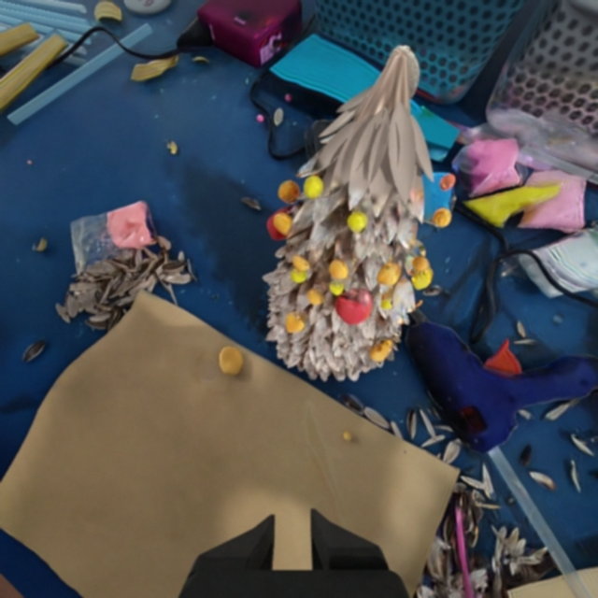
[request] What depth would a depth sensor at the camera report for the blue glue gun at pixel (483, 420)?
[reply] ~0.198 m
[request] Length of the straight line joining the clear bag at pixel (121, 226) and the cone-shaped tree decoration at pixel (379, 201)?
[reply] ~0.259 m
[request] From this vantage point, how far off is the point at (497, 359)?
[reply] ~0.217 m
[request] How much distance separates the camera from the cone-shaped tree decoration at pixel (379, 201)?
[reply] ~0.080 m
